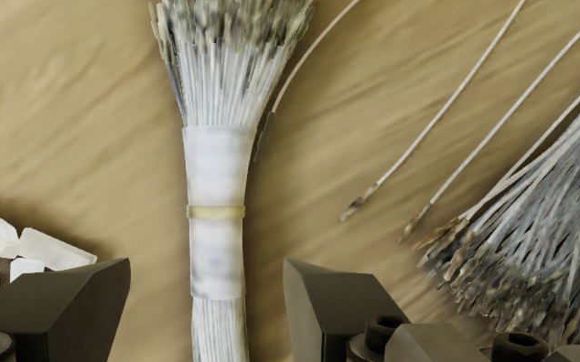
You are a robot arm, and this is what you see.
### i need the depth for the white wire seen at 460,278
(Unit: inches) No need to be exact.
7 in

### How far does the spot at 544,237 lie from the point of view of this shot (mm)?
198 mm

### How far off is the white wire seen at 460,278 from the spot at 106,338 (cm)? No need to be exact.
12 cm

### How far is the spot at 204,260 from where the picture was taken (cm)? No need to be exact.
17 cm

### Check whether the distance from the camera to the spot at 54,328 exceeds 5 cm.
Yes

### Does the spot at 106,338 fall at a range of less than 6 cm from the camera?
No

